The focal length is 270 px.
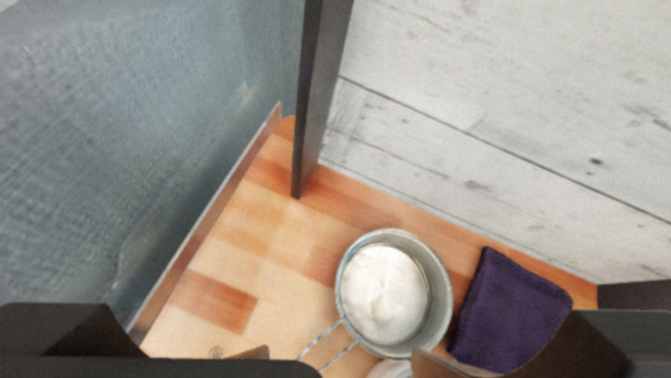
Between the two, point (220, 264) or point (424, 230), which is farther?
point (424, 230)

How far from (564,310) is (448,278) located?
13.4 centimetres

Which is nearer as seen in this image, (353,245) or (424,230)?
(353,245)

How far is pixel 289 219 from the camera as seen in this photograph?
257mm

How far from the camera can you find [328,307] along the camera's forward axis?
9.14 inches

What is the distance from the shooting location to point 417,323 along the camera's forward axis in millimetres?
237

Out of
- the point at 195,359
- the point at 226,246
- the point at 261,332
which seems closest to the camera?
the point at 195,359

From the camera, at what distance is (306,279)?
0.238 metres

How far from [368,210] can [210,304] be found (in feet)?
0.519

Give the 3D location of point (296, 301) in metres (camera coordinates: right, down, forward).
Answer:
(-0.033, 0.094, 0.230)

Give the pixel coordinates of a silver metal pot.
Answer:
(379, 271)

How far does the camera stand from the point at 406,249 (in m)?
0.260

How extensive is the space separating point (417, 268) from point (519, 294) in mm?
100

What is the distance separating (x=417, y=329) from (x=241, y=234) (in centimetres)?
17.4

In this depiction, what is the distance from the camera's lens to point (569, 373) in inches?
1.89

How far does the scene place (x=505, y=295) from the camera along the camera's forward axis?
0.826ft

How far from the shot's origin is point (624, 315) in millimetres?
46

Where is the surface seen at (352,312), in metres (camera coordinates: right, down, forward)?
(0.014, 0.105, 0.233)
